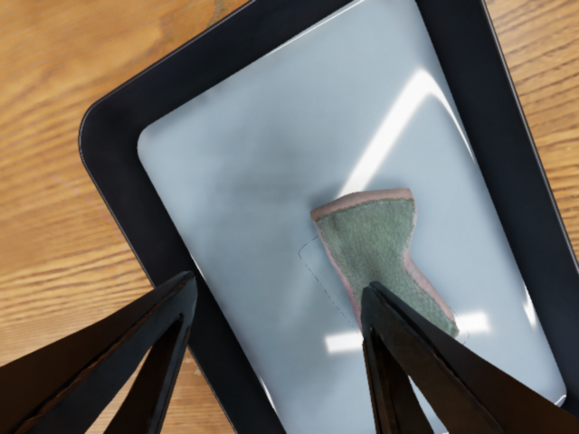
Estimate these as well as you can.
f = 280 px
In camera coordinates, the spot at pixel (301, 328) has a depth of 17.6 cm.
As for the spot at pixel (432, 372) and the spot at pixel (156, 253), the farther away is the spot at pixel (156, 253).
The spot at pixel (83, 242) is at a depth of 20.0 cm.
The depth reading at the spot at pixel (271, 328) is 17.9 cm.
